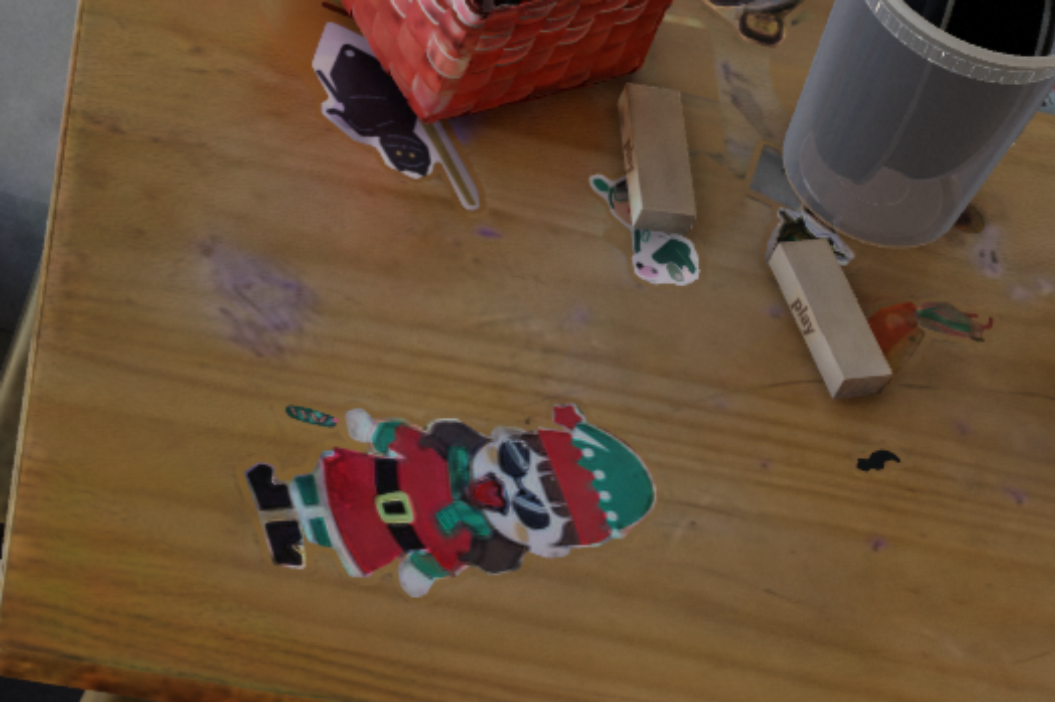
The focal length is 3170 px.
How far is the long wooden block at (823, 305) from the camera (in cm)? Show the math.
Physical size: about 7.8 cm
Opposite edges: (793, 241), (867, 396)
Size in pixels = sqrt((867 - 793)^2 + (396 - 241)^2) = 172 px
Depth = focal length * physical size / size in pixels = 3170 * 7.8 / 172 = 143.8 cm
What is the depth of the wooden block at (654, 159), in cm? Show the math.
Physical size: about 2.8 cm
Opposite edges: (624, 163), (688, 155)
Size in pixels = sqrt((688 - 624)^2 + (163 - 155)^2) = 64 px
Depth = focal length * physical size / size in pixels = 3170 * 2.8 / 64 = 138.7 cm
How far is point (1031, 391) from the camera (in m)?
1.385
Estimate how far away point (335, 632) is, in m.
1.191
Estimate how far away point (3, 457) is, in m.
1.778
